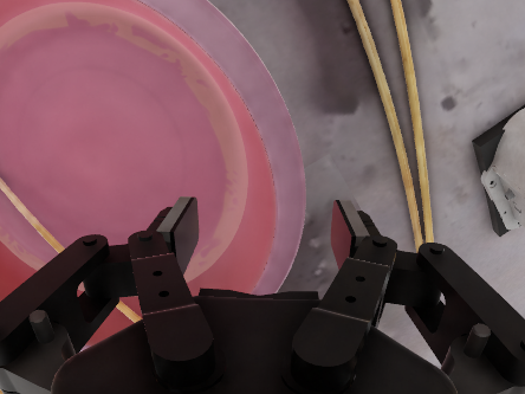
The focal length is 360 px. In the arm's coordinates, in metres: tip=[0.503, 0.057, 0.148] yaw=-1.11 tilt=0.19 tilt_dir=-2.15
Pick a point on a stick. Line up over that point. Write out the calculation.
Stick: at (406, 60)
Where the gripper would land: (252, 119)
Error right in the picture ≈ 0.189 m
Error up in the picture ≈ 0.032 m
Picture right, in the arm's axes = (cos(yaw), sin(yaw)) = (cos(-1.11), sin(-1.11)) = (0.445, -0.896)
Picture up, in the arm's axes = (-sin(yaw), cos(yaw)) = (0.896, 0.445)
Move = error right × picture right + error up × picture up = 0.189 × (0.445, -0.896) + 0.032 × (0.896, 0.445) = (0.113, -0.155) m
Goal = tip + move = (0.503, 0.057) + (0.113, -0.155) = (0.616, -0.098) m
Distance to move = √(0.113² + (-0.155)²) = 0.192 m
Already lined up (within 0.02 m)? 0.192 ≥ 0.02, so no
